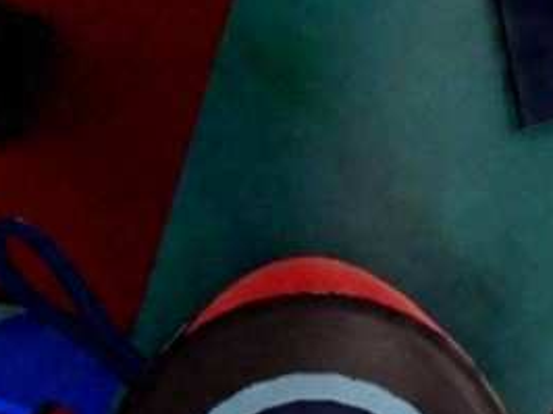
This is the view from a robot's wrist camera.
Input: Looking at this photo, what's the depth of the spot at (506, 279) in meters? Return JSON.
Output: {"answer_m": 0.152}
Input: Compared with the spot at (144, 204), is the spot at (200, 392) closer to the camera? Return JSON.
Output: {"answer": true}
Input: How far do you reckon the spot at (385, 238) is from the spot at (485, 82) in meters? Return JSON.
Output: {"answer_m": 0.067}
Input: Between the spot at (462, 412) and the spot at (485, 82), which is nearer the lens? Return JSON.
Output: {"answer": "spot at (462, 412)"}
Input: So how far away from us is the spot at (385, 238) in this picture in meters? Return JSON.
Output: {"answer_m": 0.156}
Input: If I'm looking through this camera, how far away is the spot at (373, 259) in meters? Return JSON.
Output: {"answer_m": 0.156}
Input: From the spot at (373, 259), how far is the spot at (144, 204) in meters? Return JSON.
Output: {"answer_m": 0.486}
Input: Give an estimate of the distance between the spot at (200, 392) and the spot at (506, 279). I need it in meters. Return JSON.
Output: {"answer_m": 0.126}
